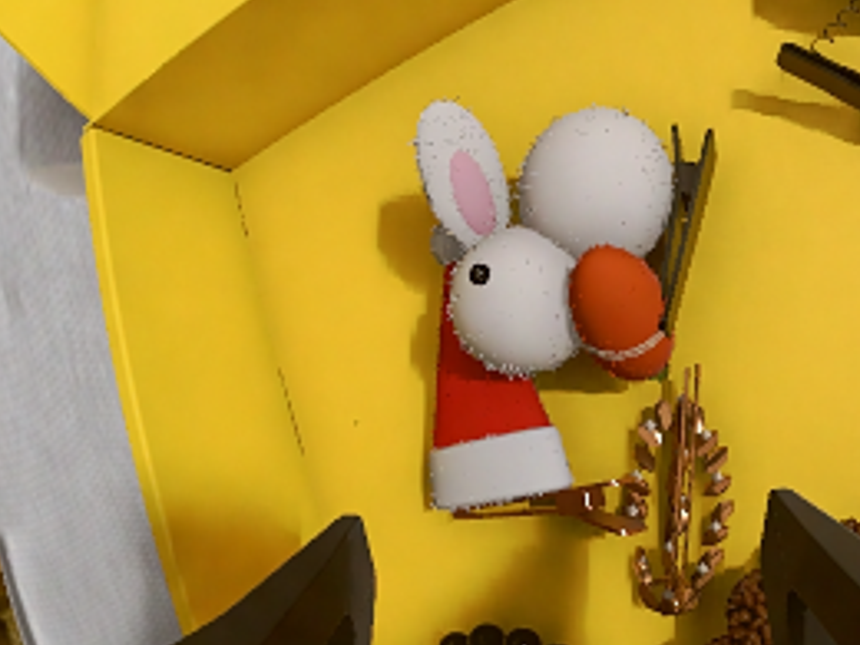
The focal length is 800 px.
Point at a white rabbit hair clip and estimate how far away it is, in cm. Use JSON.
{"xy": [537, 286], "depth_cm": 15.2}
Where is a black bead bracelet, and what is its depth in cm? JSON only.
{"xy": [481, 643], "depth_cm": 17.3}
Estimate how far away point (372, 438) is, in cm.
20.0
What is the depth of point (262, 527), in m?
0.181
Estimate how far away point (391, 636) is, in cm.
19.2
